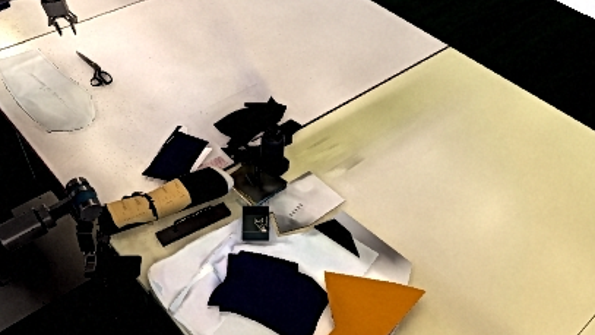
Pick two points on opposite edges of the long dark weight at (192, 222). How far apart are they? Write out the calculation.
Physical size ≈ 25.2 cm
Endpoints: (158, 239), (226, 207)
Size in the image = √((226 − 158)² + (239 − 207)²) = 75 px
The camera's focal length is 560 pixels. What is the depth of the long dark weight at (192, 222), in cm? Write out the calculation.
Distance from the camera = focal length × physical size / size in the image = 560 × 25.2 / 75 = 188.2 cm
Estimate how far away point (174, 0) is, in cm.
282.7
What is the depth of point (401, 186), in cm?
206.6
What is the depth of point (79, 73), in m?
2.389
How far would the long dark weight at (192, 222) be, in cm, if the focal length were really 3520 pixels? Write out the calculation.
Distance from the camera = focal length × physical size / size in the image = 3520 × 25.2 / 75 = 1182.7 cm
